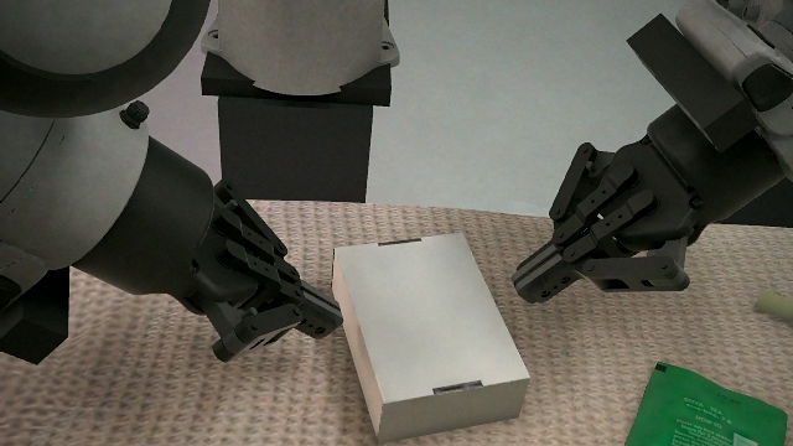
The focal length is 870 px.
Q1. I need the width of the shallow rectangular box located at (407, 299).
[A] 9.8 centimeters [B] 5.0 centimeters
A1. A

